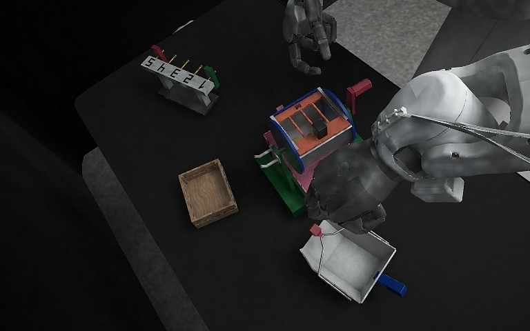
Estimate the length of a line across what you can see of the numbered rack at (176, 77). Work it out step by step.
True size ~ 19.4 cm
Opposite edges: (142, 62), (219, 98)
Apparent size = sqrt((219 - 142)**2 + (98 - 62)**2) = 85 px
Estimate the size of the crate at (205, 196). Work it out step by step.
True size ~ 11.7 cm
Opposite edges: (197, 167), (216, 220)
Apparent size = sqrt((216 - 197)**2 + (220 - 167)**2) = 56 px
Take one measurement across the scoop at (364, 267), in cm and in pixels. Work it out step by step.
True size ~ 17.7 cm
Opposite edges: (309, 227), (403, 296)
Apparent size = sqrt((403 - 309)**2 + (296 - 227)**2) = 117 px
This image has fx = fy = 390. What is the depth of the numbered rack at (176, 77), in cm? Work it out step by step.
Depth = focal length * true size / apparent size = 390 * 19.4 / 85 = 89.0 cm
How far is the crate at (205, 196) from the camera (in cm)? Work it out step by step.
Depth = focal length * true size / apparent size = 390 * 11.7 / 56 = 81.5 cm
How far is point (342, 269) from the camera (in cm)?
68.0
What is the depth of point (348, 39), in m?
1.986
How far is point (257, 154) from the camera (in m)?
0.833
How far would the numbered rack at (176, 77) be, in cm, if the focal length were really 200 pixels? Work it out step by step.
Depth = focal length * true size / apparent size = 200 * 19.4 / 85 = 45.6 cm
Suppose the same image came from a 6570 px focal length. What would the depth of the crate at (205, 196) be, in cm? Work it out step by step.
Depth = focal length * true size / apparent size = 6570 * 11.7 / 56 = 1372.7 cm
